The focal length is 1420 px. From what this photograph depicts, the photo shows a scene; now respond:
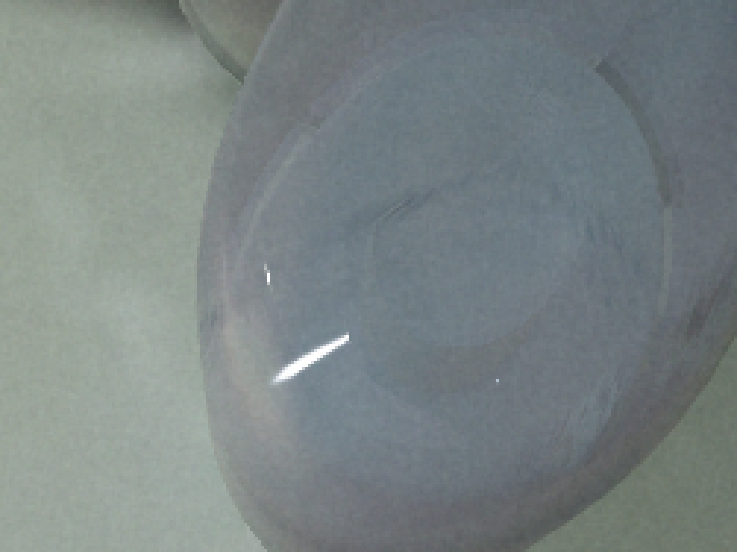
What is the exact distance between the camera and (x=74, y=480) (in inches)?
7.78

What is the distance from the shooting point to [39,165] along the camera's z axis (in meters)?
0.21

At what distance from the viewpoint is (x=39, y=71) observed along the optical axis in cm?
21.7

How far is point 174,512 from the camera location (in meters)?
0.20

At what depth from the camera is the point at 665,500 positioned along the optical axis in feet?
0.67

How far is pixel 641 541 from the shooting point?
202 millimetres

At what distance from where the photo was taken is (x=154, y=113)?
0.710ft

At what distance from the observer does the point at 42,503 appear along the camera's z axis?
196 mm
